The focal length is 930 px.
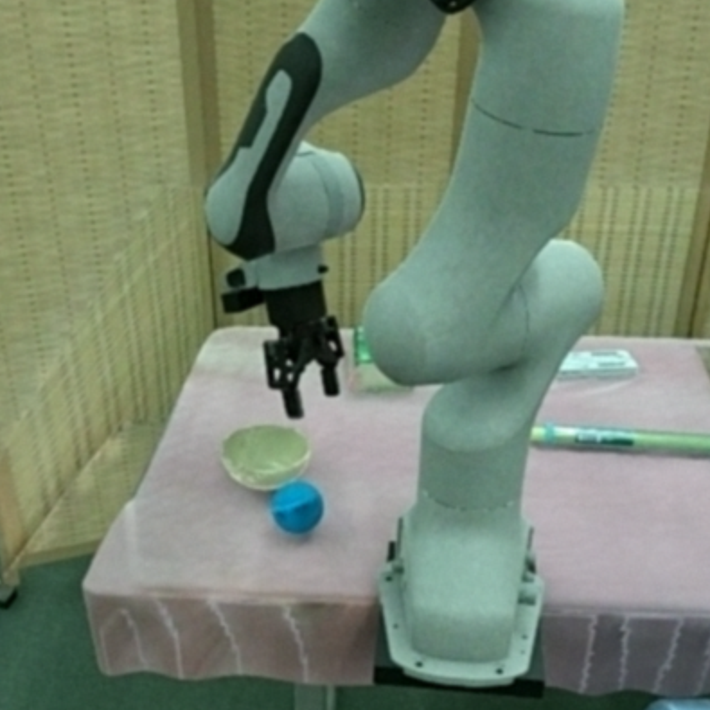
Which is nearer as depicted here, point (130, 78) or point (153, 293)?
point (130, 78)

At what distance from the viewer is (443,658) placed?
0.90m

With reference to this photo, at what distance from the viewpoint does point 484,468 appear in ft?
2.92

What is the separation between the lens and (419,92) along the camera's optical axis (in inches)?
69.76

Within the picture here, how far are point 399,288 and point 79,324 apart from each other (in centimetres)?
128.2

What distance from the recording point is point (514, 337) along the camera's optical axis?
2.724 ft

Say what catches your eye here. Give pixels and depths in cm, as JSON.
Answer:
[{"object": "blue ball", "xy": [290, 509], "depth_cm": 110.2}, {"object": "bowl", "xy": [250, 459], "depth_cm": 125.7}]

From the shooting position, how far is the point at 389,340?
798 millimetres

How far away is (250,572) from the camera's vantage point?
1.07 m

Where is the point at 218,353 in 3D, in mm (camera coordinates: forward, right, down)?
(1581, -231, -2)

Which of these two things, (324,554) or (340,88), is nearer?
(340,88)

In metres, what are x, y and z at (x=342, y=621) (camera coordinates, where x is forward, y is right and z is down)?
(1.042, -0.015, 0.304)

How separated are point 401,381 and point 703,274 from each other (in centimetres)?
131.4

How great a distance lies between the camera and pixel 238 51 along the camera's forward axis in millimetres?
1780

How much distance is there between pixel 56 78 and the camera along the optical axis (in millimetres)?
1724

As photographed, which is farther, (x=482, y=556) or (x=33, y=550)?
(x=33, y=550)

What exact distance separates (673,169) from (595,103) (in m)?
1.21

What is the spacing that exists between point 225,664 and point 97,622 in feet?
0.52
